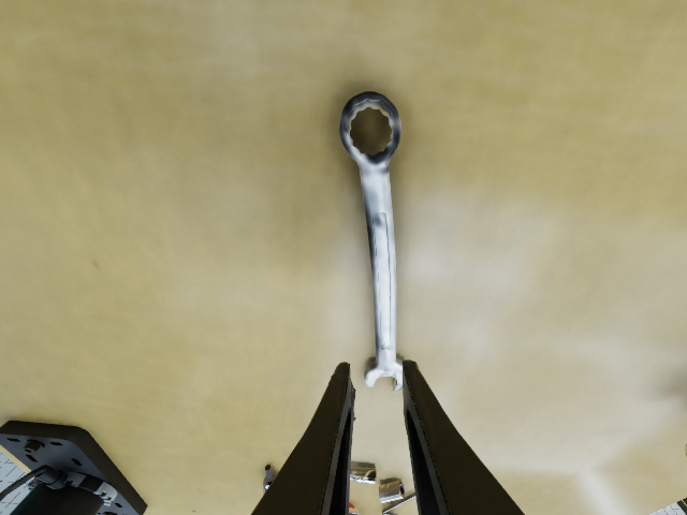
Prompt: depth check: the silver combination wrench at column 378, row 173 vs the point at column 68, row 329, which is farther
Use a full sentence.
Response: Of the silver combination wrench at column 378, row 173 and the point at column 68, row 329, the one with the larger depth is the point at column 68, row 329.

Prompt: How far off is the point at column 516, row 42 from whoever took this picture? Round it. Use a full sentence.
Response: By my estimate, the point at column 516, row 42 is 3 inches from the camera.

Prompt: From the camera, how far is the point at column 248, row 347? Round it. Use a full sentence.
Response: The camera depth at the point at column 248, row 347 is 7 inches.

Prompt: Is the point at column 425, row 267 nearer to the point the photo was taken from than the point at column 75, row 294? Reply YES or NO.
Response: YES

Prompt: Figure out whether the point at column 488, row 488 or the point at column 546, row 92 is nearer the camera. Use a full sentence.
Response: In the depth comparison of the point at column 546, row 92 and the point at column 488, row 488, the closer one is the point at column 488, row 488.

